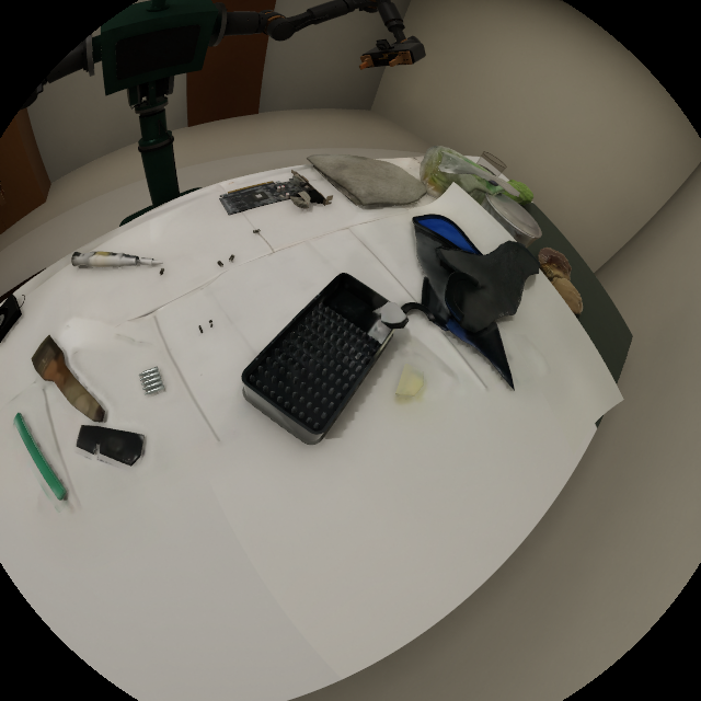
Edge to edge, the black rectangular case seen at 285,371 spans 9.0 cm.
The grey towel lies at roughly 45.5 cm from the camera.
